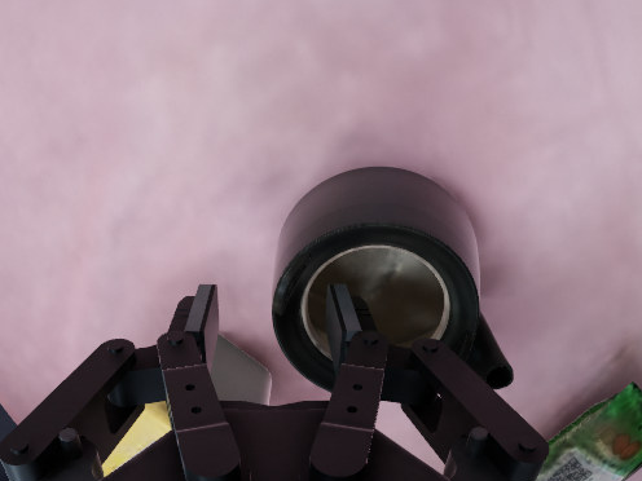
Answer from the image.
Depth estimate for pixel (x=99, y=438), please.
11.8 centimeters

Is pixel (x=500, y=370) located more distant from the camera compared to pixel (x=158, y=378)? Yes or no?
Yes

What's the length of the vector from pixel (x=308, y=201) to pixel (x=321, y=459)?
13.1 centimeters

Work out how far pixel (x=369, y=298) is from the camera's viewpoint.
23.8 centimeters

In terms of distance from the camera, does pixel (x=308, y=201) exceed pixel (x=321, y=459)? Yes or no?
Yes

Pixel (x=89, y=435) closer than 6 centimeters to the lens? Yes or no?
No

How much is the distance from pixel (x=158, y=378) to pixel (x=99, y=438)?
2.8 centimeters

